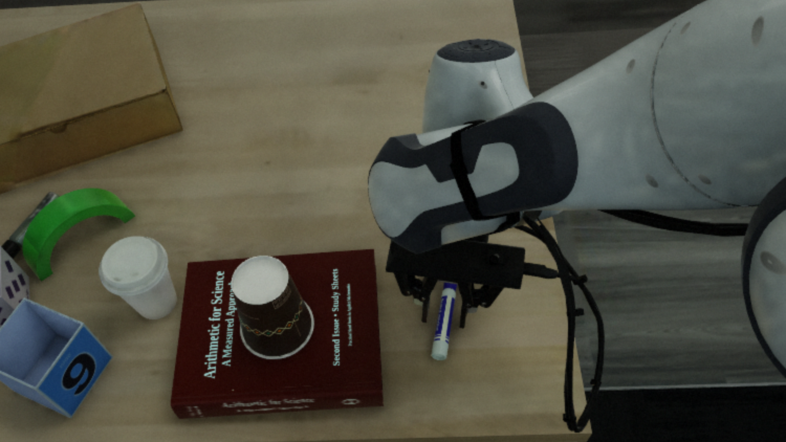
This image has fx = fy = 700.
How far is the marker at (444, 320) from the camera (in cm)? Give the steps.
True span ≈ 9.3 cm
Endpoints: (438, 360), (450, 288)
Span in pixels = √((450 - 438)² + (360 - 288)²) = 73 px
Distance from the camera = focal length · true span / span in pixels = 700 · 9.3 / 73 = 89.2 cm
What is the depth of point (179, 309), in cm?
90.6
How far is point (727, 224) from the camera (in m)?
0.421
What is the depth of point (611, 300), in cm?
184.9
